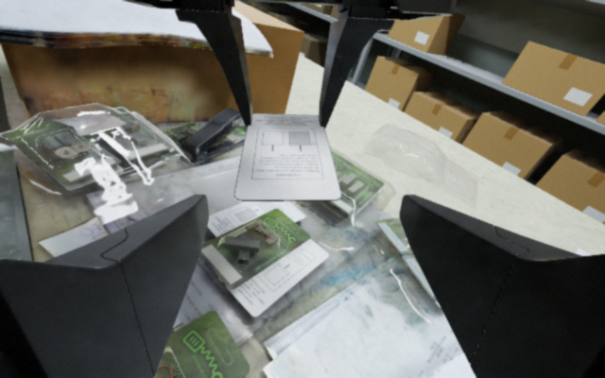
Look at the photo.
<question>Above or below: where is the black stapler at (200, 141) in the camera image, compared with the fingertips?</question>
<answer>above</answer>
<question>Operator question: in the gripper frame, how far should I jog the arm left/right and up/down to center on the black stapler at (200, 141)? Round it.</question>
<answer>left 0.12 m, down 0.05 m</answer>
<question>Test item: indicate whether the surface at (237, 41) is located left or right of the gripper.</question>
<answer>left</answer>
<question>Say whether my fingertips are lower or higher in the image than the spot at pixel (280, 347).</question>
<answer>higher</answer>
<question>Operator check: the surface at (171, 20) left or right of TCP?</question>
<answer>left</answer>
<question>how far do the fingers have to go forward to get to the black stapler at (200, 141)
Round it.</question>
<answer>0.28 m</answer>
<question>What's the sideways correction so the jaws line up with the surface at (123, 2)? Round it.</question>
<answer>left 0.18 m</answer>
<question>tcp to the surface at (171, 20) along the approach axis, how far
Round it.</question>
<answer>0.29 m</answer>
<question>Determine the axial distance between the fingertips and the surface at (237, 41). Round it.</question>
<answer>0.10 m</answer>
